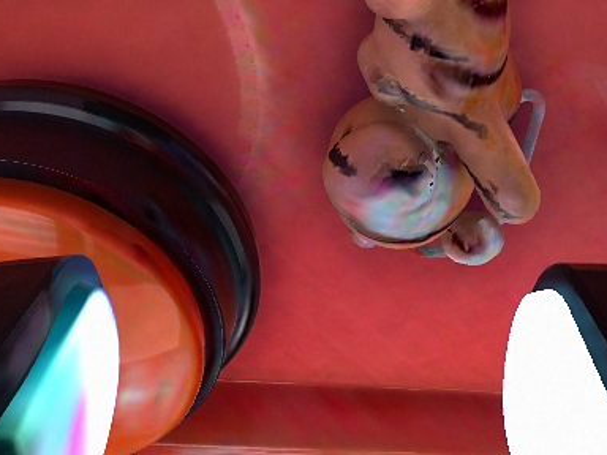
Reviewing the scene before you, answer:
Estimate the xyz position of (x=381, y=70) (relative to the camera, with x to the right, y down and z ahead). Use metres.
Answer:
(0.013, -0.026, 0.115)

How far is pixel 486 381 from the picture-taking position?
18.3cm

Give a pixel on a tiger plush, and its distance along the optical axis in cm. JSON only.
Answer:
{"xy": [454, 90], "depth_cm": 10.9}

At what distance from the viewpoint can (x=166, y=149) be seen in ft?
0.452

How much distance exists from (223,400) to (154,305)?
66 millimetres

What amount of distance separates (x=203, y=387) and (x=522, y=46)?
0.096 m

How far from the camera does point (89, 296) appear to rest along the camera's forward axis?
0.069 metres

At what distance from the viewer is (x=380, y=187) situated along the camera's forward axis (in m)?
0.116

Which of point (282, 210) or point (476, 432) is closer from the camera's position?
point (282, 210)

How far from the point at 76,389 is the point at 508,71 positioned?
0.087m

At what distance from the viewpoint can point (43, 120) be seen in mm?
133

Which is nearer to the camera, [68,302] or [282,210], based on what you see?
[68,302]

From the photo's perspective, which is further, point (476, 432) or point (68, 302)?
point (476, 432)

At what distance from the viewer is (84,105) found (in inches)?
5.28

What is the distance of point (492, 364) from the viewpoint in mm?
179

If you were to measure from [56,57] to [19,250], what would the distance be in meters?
0.043

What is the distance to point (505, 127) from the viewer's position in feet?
0.370

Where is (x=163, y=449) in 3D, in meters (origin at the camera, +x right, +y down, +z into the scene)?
(-0.036, 0.057, 0.181)
